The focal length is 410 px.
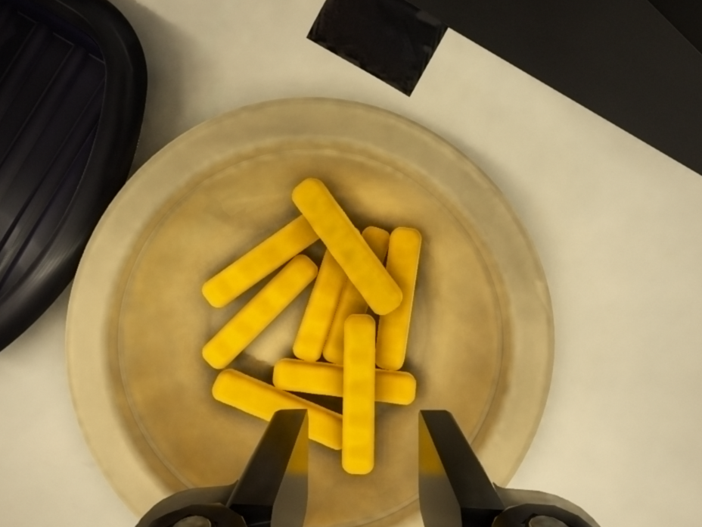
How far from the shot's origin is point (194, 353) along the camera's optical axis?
16.4 cm

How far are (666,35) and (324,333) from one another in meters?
1.220

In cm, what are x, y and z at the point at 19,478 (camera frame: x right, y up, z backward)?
(-13.7, -8.9, -17.2)

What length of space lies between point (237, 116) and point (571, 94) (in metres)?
1.042

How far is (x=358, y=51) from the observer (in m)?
0.167

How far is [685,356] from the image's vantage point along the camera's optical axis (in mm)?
169

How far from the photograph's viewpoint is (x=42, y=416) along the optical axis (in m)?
0.171

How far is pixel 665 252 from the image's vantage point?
6.62 inches

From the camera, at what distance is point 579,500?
0.559ft

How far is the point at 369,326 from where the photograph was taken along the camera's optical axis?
0.473 feet

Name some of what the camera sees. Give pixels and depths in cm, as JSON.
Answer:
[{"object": "yellow potato fry", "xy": [358, 413], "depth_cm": 14.3}]

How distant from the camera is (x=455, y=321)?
0.157m

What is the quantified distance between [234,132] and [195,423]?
0.107m

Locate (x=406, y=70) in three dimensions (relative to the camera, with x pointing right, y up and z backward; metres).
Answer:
(0.023, 0.080, -0.167)

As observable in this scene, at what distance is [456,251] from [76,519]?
0.189 meters

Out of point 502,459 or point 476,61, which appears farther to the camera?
point 476,61

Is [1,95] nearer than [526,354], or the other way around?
[526,354]
